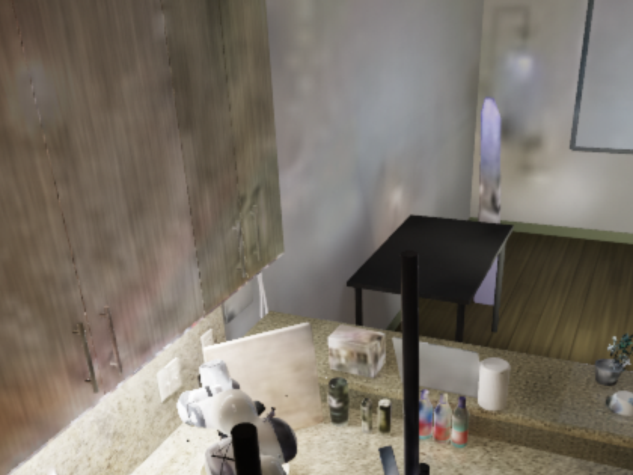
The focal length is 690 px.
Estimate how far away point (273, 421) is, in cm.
159.0
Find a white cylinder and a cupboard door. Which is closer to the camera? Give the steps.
White cylinder: pixel (498, 389), depth ≈ 223.0 cm
Cupboard door: pixel (89, 139), depth ≈ 146.7 cm
Depths: 146.7 < 223.0
Closer to the camera: cupboard door
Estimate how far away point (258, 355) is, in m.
2.318
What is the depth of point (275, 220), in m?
2.264
